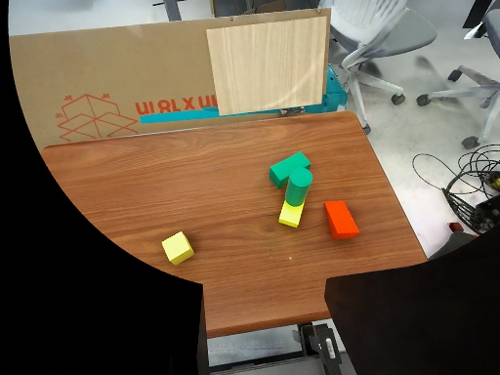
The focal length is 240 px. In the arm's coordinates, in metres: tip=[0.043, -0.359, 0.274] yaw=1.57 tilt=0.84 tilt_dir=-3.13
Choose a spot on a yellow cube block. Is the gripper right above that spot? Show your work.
Yellow cube block: pixel (174, 249)
Spot straight below the gripper: (251, 308)
Gap right in the picture ≈ -0.100 m
Gap up in the picture ≈ 0.069 m
Picture right, in the arm's axes = (cos(yaw), sin(yaw)) = (cos(1.57), sin(1.57)) = (0.001, 1.000)
Picture up, in the arm's axes = (-sin(yaw), cos(yaw)) = (-1.000, 0.001)
Move = gap right · picture right + gap up · picture up = -0.100 · (0.001, 1.000) + 0.069 · (-1.000, 0.001) = (-0.069, -0.100) m
New position = tip + move = (0.043, -0.359) + (-0.069, -0.100) = (-0.026, -0.459) m
Length of the move = √((-0.069)² + (-0.100)²) = 0.121 m
Lined up (within 0.02 m)? 0.121 ≥ 0.02, so no
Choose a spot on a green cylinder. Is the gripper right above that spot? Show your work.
Green cylinder: pixel (295, 184)
Spot straight below the gripper: (251, 308)
Gap right in the picture ≈ 0.059 m
Gap up in the picture ≈ 0.140 m
Picture right, in the arm's axes = (cos(yaw), sin(yaw)) = (cos(1.57), sin(1.57)) = (0.001, 1.000)
Picture up, in the arm's axes = (-sin(yaw), cos(yaw)) = (-1.000, 0.001)
Move = gap right · picture right + gap up · picture up = 0.059 · (0.001, 1.000) + 0.140 · (-1.000, 0.001) = (-0.140, 0.059) m
New position = tip + move = (0.043, -0.359) + (-0.140, 0.059) = (-0.097, -0.300) m
Length of the move = √((-0.140)² + 0.059²) = 0.152 m
Lined up (within 0.02 m)? 0.152 ≥ 0.02, so no
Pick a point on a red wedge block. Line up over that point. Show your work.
Red wedge block: pixel (339, 228)
Spot straight below the gripper: (251, 308)
Gap right in the picture ≈ 0.123 m
Gap up in the picture ≈ 0.099 m
Picture right, in the arm's axes = (cos(yaw), sin(yaw)) = (cos(1.57), sin(1.57)) = (0.001, 1.000)
Picture up, in the arm's axes = (-sin(yaw), cos(yaw)) = (-1.000, 0.001)
Move = gap right · picture right + gap up · picture up = 0.123 · (0.001, 1.000) + 0.099 · (-1.000, 0.001) = (-0.099, 0.123) m
New position = tip + move = (0.043, -0.359) + (-0.099, 0.123) = (-0.056, -0.236) m
Length of the move = √((-0.099)² + 0.123²) = 0.158 m
Lined up to begin with (within 0.02 m)? 0.158 ≥ 0.02, so no
